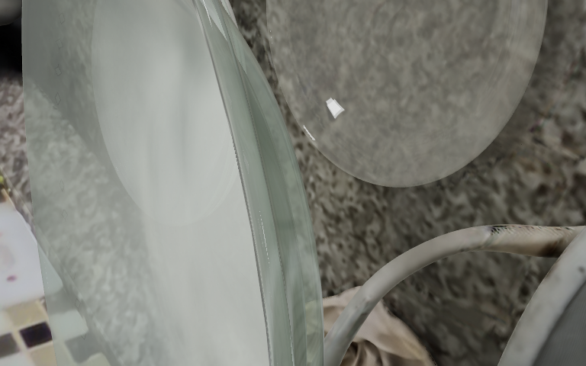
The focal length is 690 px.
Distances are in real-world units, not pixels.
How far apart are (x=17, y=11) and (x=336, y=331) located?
2.497 feet

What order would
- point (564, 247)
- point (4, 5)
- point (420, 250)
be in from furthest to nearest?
point (4, 5) → point (564, 247) → point (420, 250)

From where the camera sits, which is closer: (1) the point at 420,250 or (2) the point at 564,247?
(1) the point at 420,250

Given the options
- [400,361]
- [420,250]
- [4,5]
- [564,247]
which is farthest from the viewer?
[4,5]

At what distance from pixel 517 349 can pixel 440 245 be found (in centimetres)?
5.1

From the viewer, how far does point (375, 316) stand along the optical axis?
436 millimetres

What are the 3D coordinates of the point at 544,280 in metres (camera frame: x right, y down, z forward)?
(0.080, 0.031, 0.218)

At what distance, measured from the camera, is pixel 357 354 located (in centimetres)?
45.3

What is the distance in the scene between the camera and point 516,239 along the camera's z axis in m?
0.217

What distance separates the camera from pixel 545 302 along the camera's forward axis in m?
0.217

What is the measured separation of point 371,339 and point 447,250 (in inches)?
9.69

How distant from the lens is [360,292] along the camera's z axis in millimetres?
205

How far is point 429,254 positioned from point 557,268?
43mm

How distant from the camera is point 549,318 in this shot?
0.709 ft

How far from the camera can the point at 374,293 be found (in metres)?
0.202

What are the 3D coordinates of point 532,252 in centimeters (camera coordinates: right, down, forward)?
(7.7, 2.2, 22.2)

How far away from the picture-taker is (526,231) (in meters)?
0.219

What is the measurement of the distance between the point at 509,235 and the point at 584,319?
45 mm

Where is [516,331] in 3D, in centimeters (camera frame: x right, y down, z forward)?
(7.4, 4.9, 22.7)

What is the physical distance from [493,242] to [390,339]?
0.231m

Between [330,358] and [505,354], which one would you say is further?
[505,354]

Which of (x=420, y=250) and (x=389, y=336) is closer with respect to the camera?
(x=420, y=250)

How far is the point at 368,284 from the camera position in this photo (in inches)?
8.02
